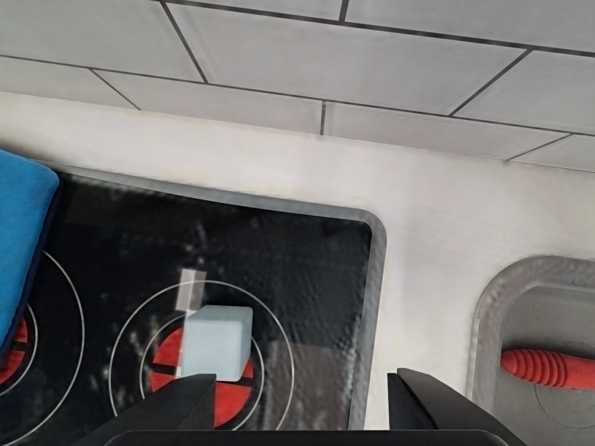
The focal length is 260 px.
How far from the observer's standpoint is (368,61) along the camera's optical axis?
3.19 inches

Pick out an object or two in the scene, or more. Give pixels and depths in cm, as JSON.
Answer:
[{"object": "cube", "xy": [226, 339], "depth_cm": 10.5}, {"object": "spoon", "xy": [581, 376], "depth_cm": 17.7}]

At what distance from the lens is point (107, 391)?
0.128 metres

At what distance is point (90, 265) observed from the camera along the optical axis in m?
0.132

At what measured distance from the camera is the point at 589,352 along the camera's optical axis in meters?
0.195

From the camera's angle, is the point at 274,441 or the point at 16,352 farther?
the point at 16,352

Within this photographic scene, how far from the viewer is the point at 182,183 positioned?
13.9 cm

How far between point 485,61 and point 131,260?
0.163 m

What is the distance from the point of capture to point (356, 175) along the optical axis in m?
0.139

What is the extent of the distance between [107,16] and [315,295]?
0.129 m

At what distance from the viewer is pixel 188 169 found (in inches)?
5.50

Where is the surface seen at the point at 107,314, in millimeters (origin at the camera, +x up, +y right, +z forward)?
(-46, -95, 130)

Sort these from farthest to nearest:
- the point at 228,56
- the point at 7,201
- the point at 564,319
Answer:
the point at 564,319 → the point at 7,201 → the point at 228,56

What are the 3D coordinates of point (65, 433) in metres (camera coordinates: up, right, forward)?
(-0.102, -0.112, 0.126)

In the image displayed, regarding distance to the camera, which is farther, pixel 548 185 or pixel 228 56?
pixel 548 185

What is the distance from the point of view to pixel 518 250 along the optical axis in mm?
136

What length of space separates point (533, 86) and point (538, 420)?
0.790ft

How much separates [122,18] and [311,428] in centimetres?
17.8
